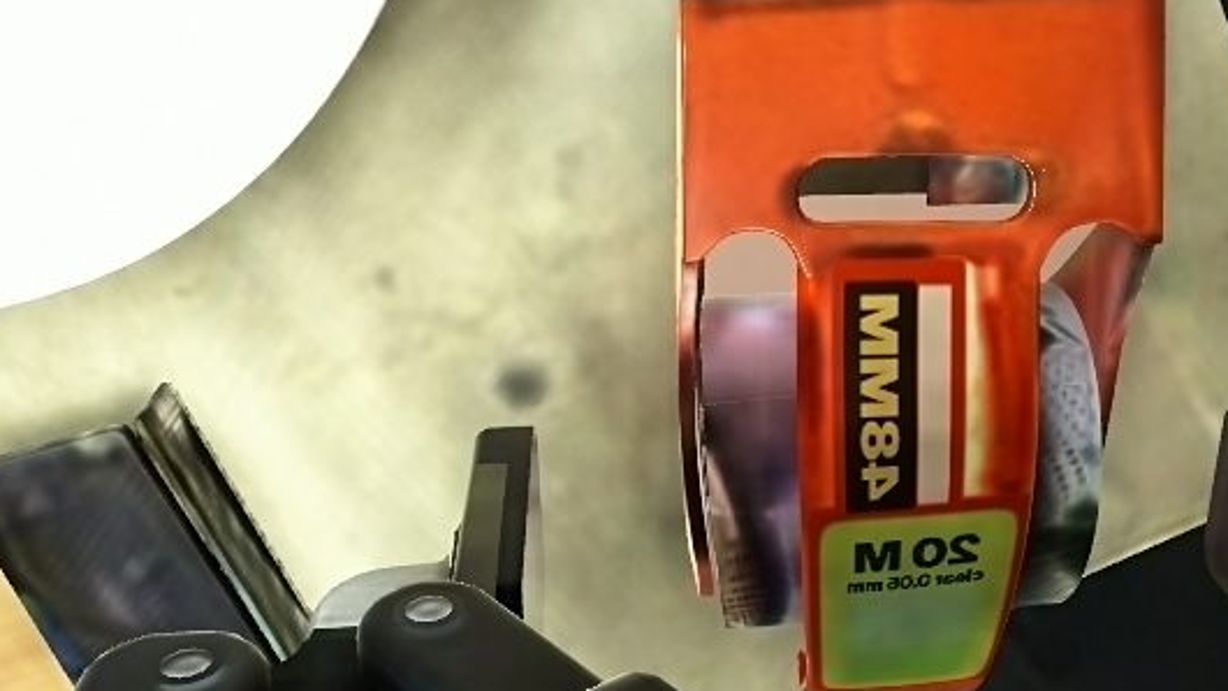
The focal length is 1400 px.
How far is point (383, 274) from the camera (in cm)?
22.2
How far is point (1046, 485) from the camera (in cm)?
18.1
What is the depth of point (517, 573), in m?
0.123
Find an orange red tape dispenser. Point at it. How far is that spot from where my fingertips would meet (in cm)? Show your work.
Where the fingertips would meet: pixel (861, 451), depth: about 16.9 cm
Orange red tape dispenser: pixel (846, 344), depth: about 16.4 cm
Ahead = object depth - fingertip depth = 16.4 - 16.9 = -0.5 cm
Right of the fingertips: about -0.3 cm
Down from the fingertips: about -1.3 cm
Total distance = sqrt(ahead^2 + right^2 + down^2) = sqrt((-0.5)^2 + (-0.3)^2 + (-1.3)^2) = 1.4 cm
